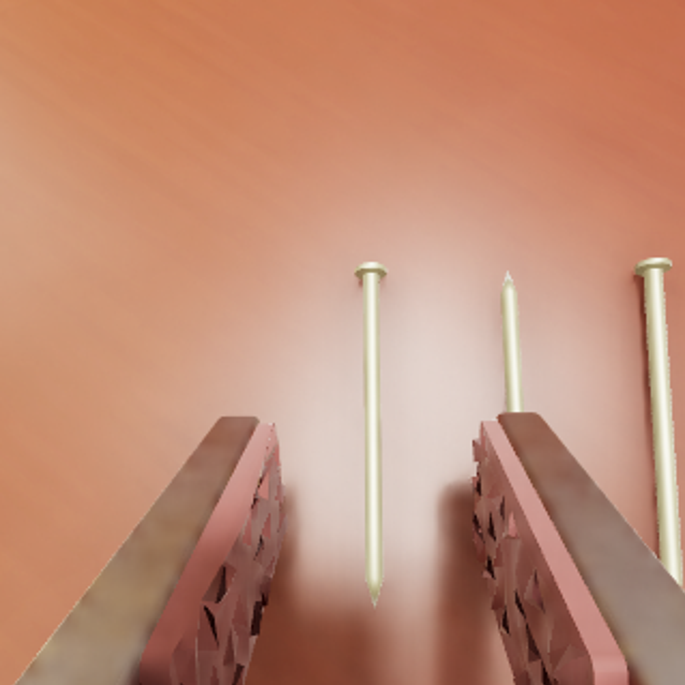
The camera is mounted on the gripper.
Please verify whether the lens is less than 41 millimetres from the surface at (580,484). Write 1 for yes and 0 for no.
0
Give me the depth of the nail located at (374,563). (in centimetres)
Around 9.1 centimetres.
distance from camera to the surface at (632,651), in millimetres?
I'd estimate 33 millimetres.
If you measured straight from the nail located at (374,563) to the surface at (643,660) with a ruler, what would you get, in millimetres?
Roughly 63 millimetres in a straight line.
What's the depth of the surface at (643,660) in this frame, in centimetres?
3.2 centimetres, roughly.
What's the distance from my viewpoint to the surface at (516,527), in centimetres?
About 5.0 centimetres from the camera.
